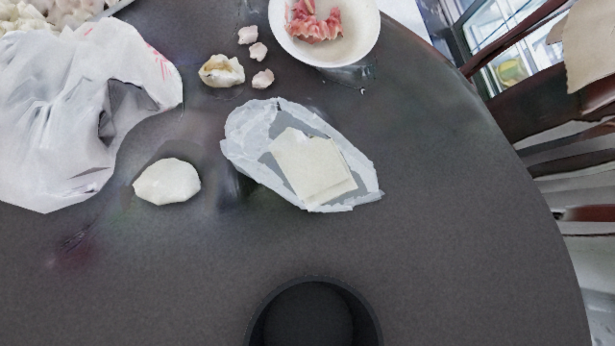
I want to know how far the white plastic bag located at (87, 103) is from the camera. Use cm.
32.0 centimetres
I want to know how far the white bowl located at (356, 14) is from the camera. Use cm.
44.9 centimetres
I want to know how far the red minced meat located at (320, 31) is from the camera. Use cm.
43.9 centimetres
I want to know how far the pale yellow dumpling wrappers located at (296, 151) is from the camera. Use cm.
40.4 centimetres
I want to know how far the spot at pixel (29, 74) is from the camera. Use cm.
31.8 centimetres
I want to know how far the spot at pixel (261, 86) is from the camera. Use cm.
42.8 centimetres
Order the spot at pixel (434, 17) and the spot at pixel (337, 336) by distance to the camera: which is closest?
the spot at pixel (337, 336)
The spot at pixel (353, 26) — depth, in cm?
45.6 centimetres
